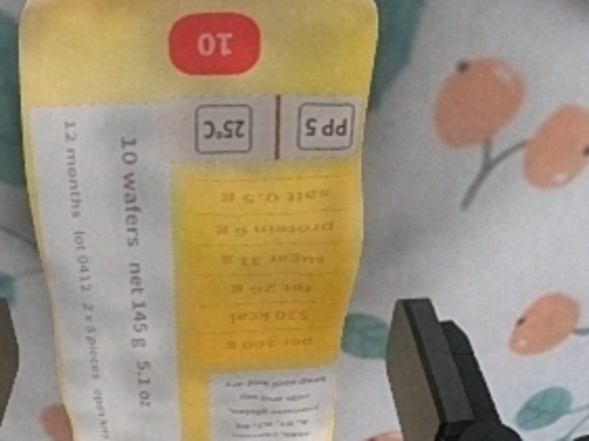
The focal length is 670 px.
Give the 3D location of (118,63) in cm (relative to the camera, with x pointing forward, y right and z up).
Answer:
(11.7, -3.2, 2.8)

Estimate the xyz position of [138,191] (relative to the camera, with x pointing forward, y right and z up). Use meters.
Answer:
(0.129, -0.031, 0.006)

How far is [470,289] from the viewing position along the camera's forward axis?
0.187 metres

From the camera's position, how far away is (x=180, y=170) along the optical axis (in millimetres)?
128

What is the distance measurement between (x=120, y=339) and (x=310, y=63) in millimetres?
77

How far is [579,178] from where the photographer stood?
171 mm

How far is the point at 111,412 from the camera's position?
0.538 feet

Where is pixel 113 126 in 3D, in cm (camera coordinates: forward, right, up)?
(12.2, -3.4, 1.7)

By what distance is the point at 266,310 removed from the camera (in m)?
0.149

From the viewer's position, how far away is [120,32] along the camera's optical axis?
0.114m

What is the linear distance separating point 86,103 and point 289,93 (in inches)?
1.50

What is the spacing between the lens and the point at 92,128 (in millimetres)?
122

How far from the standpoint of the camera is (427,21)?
143 millimetres

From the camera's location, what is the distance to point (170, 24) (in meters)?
0.114
